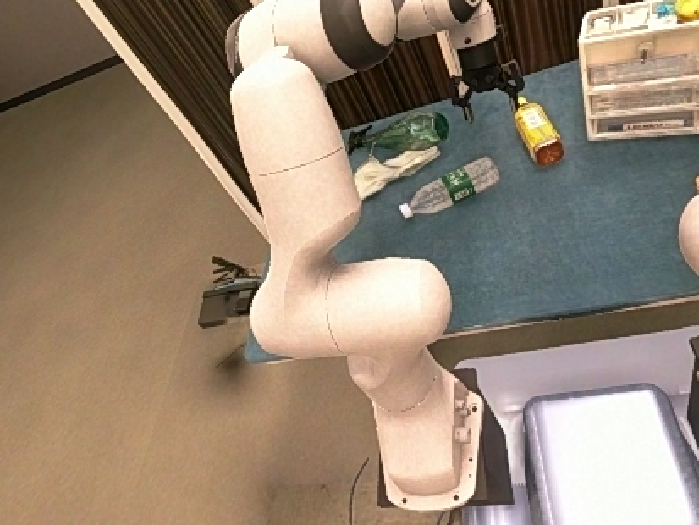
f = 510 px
The camera sees the off-white cloth @ (408, 163) at a depth of 1.2 m.
The range from the camera to the green spray bottle @ (393, 138) is 1.3 m.
The longest visible dimension of the green spray bottle @ (393, 138) is 0.2 m.
